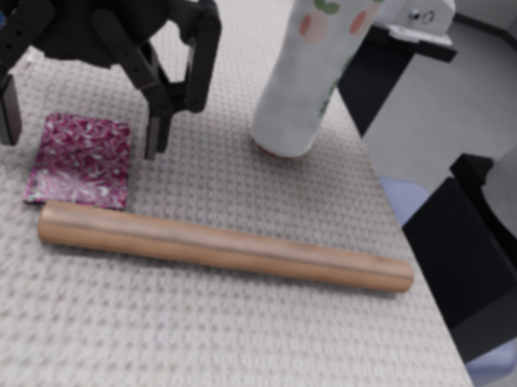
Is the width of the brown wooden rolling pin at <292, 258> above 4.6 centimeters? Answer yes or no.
No.
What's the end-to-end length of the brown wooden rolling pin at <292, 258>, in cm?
23.8 centimeters end to end.
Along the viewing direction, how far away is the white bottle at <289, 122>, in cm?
The depth is 30.6 centimeters.
